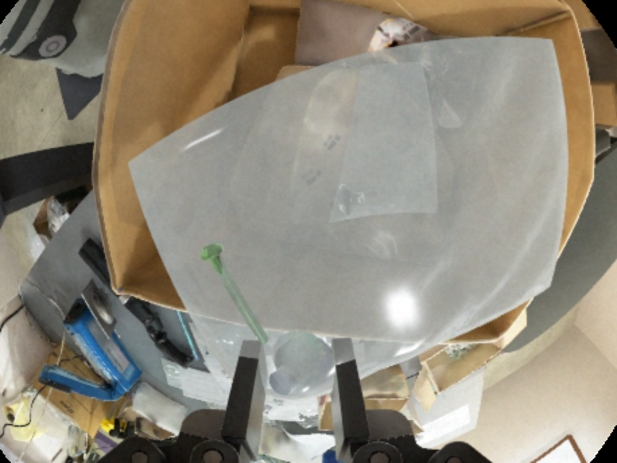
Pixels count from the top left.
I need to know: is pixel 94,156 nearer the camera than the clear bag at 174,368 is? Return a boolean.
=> true
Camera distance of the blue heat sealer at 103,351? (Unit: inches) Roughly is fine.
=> roughly 14 inches
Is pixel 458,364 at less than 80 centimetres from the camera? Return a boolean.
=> true
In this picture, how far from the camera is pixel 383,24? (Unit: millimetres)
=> roughly 185 millimetres
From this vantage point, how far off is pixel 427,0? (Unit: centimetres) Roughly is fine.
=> roughly 15 centimetres
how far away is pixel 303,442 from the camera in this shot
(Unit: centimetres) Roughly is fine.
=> roughly 52 centimetres
